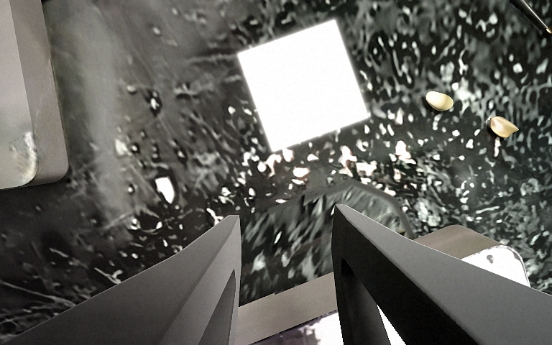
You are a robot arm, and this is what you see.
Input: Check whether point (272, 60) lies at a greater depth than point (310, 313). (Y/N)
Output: Y
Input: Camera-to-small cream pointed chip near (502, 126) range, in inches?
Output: Maybe 7 inches.
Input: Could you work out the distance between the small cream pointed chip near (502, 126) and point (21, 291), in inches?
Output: About 9 inches, straight-line.
